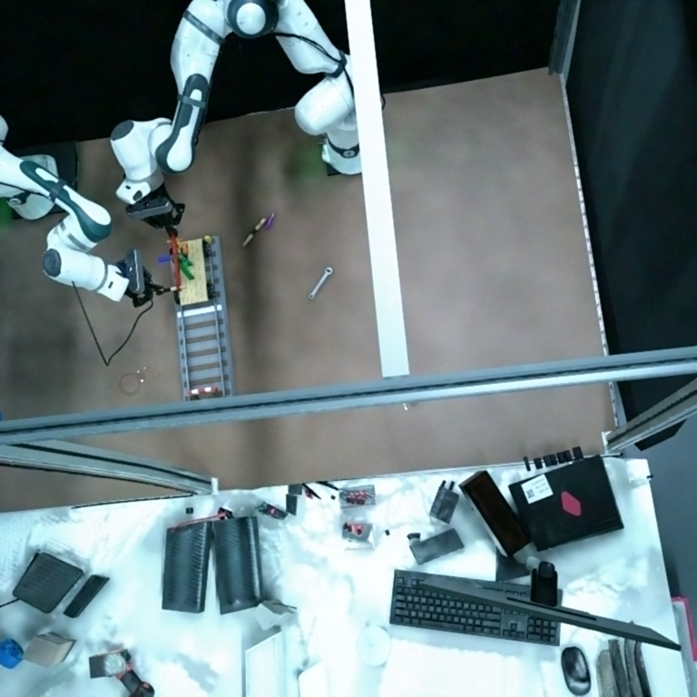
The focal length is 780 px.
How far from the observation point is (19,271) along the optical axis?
2.508 meters

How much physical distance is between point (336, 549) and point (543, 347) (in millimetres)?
821

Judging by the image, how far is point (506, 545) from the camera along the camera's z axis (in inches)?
80.48

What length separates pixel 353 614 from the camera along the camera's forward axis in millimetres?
2135

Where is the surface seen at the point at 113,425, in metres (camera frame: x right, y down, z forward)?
(-0.322, 0.105, 1.067)

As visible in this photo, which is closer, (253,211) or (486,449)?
(486,449)

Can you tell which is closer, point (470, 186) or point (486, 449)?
point (486, 449)

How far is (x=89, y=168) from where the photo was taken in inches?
100.73

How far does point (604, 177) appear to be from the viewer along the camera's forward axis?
2.095 m

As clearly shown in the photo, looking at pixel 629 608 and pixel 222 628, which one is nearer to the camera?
pixel 629 608

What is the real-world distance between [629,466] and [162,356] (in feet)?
4.562

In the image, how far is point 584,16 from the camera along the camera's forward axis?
2.116 metres

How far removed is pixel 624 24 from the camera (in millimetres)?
1715

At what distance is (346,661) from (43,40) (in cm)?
185.8

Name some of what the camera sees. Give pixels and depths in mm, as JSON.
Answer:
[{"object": "black modem", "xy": [44, 582], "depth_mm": 2232}, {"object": "greyish-beige box", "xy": [54, 652], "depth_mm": 2125}, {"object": "dark brown box", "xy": [508, 534], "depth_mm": 2048}, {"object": "screen", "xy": [544, 575], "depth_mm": 1776}, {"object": "open white box", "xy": [280, 685], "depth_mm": 2064}]

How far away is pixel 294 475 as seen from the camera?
223.6cm

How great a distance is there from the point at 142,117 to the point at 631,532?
6.279 feet

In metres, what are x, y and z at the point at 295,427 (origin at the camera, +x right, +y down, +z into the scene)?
(-0.155, 0.232, 2.267)
